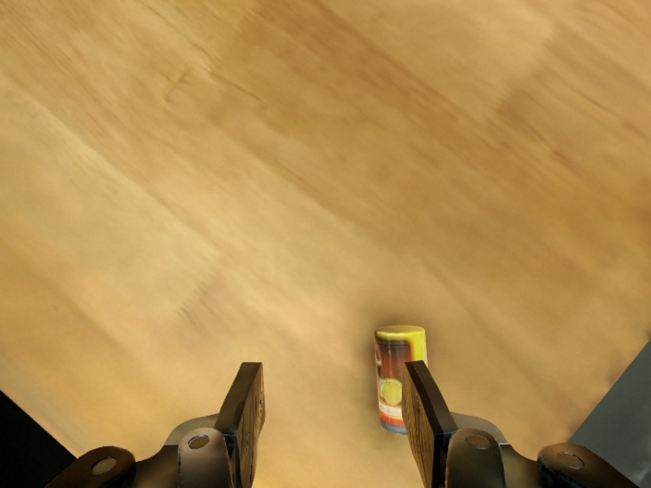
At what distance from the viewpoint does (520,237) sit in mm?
227

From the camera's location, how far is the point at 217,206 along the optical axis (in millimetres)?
232

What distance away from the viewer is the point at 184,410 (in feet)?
0.75

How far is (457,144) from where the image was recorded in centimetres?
22.9

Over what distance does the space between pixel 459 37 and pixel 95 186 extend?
9.06 inches

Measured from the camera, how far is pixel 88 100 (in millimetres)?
237

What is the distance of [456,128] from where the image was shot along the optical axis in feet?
0.75

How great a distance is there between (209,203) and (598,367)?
23.8 centimetres

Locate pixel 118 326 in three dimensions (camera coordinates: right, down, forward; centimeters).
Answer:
(-12.0, 4.8, 23.2)

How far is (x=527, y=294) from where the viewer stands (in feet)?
0.74

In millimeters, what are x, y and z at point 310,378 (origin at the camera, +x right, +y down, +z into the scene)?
(-8, 76, 227)

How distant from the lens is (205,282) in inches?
9.10

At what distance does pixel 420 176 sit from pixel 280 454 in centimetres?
17.7

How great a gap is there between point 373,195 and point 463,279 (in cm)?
6.9

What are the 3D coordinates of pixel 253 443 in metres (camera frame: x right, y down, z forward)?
(-0.020, 0.056, 0.113)

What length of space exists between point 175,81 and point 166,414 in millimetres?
194

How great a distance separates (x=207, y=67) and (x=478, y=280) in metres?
0.20

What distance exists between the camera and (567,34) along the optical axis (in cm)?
23.0
